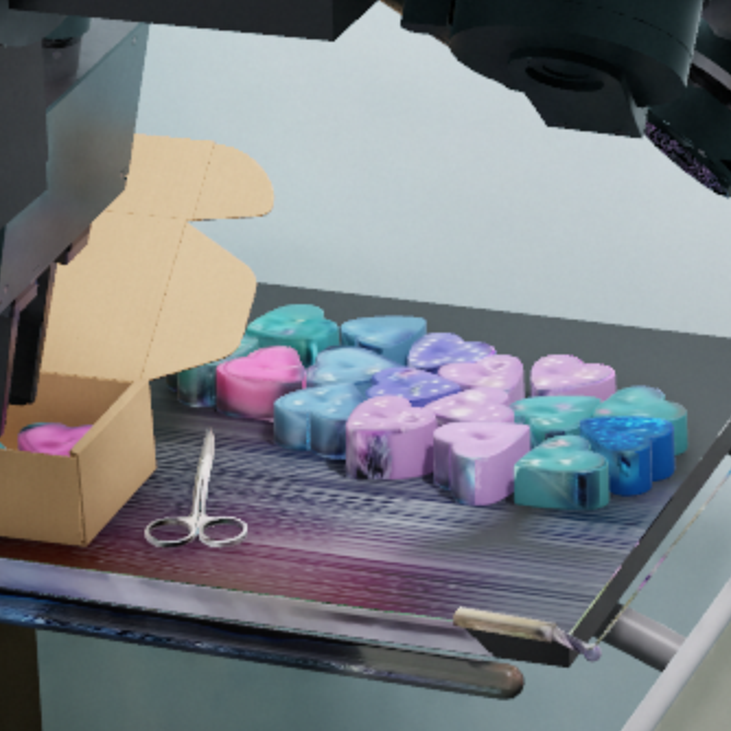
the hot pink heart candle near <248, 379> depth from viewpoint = 7.7 feet
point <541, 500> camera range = 7.4 feet
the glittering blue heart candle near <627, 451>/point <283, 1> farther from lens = The glittering blue heart candle near <627, 451>
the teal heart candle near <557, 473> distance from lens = 7.4 feet
